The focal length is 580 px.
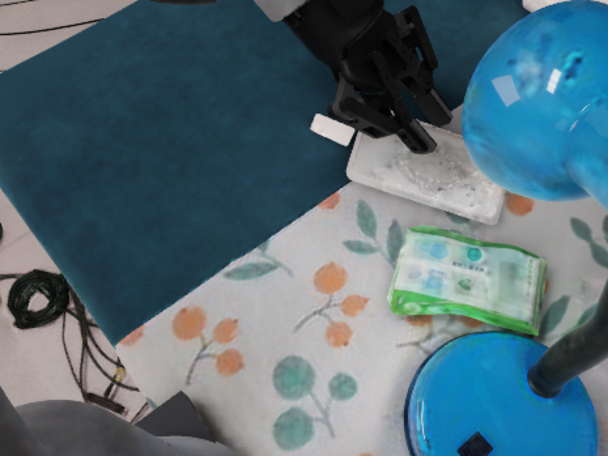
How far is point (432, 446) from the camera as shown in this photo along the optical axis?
1.355 ft

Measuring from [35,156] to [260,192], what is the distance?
0.227 m

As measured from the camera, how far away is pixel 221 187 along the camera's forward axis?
0.561 m

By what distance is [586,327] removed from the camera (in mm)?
336

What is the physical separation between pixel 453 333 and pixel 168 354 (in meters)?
0.237

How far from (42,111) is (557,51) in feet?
1.697

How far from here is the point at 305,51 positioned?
0.639 metres

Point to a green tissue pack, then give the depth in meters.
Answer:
(446, 261), 0.483 meters

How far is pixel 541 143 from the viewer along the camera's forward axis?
11.48 inches

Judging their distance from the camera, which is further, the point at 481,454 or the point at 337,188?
the point at 337,188

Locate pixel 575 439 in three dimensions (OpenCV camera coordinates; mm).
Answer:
(197, 154, 407)

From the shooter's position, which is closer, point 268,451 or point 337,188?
point 268,451

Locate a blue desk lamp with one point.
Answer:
(558, 127)

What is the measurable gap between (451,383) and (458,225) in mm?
156

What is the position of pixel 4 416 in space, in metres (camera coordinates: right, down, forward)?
(-0.059, 0.037, 0.119)

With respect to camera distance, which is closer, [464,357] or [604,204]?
[604,204]

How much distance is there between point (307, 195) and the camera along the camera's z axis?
552mm

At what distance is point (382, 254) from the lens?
0.517 metres

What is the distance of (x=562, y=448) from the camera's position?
0.405 metres
